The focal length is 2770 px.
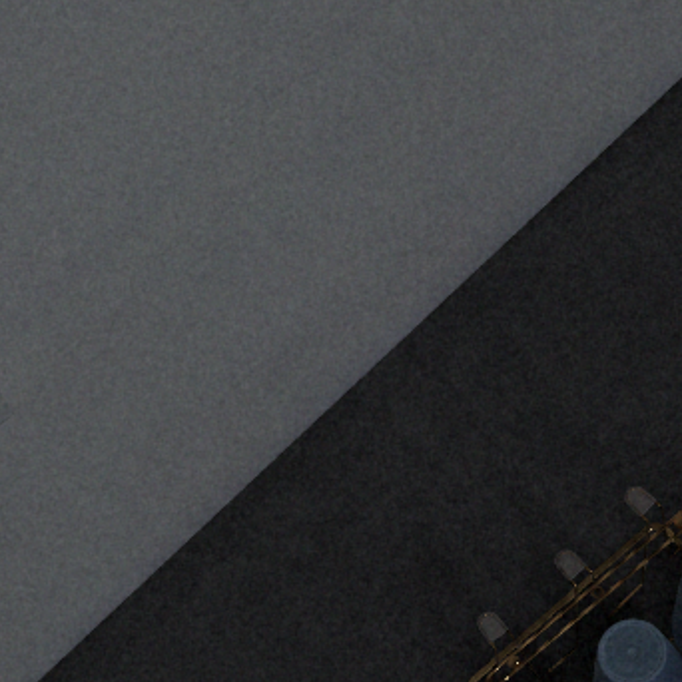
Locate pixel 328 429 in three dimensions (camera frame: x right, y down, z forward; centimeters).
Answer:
(-1.2, 8.0, 251.0)

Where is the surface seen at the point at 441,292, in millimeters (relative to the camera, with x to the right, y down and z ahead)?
(92, -44, 2525)

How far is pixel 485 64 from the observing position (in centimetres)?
226.3

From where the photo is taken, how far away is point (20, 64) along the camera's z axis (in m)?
1.760

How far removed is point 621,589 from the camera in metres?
2.420

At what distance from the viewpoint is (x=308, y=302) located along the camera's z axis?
7.630 feet

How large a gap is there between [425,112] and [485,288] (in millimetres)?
336

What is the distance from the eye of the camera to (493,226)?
98.78 inches

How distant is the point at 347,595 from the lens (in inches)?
96.44

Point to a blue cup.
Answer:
[631, 675]

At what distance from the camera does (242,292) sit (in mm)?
2220

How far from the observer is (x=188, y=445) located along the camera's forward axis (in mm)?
2347
